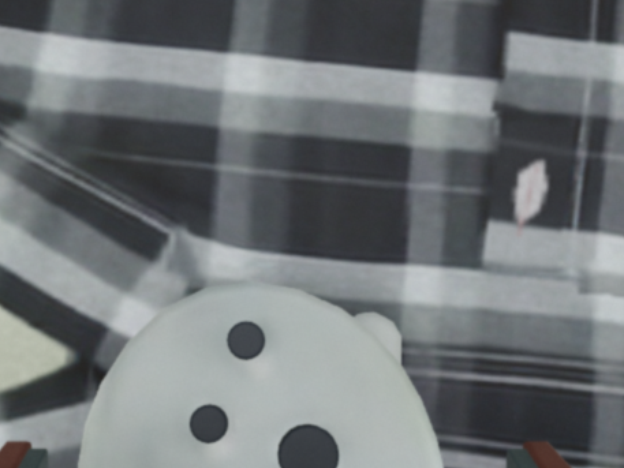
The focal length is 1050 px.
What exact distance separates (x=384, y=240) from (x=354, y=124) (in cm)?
3.1

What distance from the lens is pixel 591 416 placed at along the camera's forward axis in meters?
0.27

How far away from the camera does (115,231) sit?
267 millimetres

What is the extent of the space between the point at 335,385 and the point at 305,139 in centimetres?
8.4

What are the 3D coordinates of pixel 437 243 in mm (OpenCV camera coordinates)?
(33, 3, 276)

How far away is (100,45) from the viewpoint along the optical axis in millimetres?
274

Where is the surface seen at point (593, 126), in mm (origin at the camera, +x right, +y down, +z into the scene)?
(73, -28, 279)

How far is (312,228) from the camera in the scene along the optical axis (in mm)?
275

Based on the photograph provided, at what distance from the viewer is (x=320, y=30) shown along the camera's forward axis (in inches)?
11.02

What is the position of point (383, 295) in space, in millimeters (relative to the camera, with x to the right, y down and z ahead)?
(18, 16, 274)

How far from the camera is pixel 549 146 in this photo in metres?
0.28

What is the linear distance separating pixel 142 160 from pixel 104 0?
4.3 centimetres

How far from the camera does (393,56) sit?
28.0 cm

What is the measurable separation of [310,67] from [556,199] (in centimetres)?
7.3

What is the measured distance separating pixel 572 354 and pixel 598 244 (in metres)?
0.03

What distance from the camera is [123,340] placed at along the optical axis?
0.26 m

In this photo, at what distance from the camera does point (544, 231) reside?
277mm

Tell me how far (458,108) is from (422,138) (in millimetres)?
12
